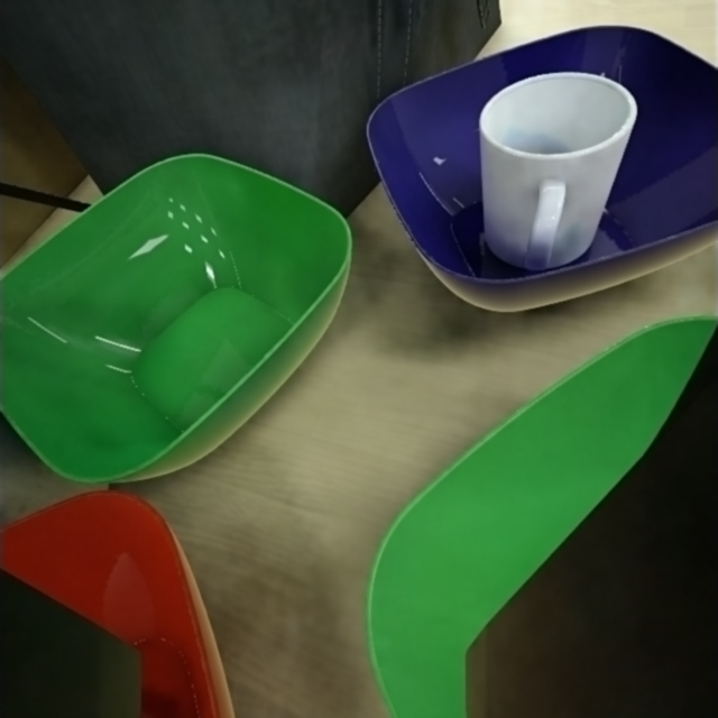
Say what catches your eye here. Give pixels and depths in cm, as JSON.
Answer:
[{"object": "green bowl", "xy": [223, 302], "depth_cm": 35.3}, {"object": "white cup", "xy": [542, 191], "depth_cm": 23.9}]

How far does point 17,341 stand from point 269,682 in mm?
252

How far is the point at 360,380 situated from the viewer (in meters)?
0.296

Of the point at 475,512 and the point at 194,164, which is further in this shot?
the point at 194,164

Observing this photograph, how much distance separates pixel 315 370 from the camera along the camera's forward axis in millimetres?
308

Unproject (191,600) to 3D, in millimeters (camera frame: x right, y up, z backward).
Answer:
(-59, -86, -164)

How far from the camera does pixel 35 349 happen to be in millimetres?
301

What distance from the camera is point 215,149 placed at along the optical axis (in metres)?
0.344

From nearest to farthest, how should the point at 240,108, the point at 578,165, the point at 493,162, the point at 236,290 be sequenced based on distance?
1. the point at 578,165
2. the point at 493,162
3. the point at 240,108
4. the point at 236,290

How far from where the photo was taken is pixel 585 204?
26.0cm

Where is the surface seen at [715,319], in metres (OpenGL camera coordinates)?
(0.138, 0.015, -0.179)

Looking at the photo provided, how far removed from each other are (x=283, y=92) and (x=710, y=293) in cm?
29.5

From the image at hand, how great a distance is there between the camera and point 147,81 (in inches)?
12.41

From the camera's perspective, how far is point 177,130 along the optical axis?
1.108 feet

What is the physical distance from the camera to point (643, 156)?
305mm

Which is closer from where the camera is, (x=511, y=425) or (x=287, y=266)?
(x=511, y=425)

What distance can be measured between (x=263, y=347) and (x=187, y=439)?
12.6cm

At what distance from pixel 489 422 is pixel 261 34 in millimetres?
271
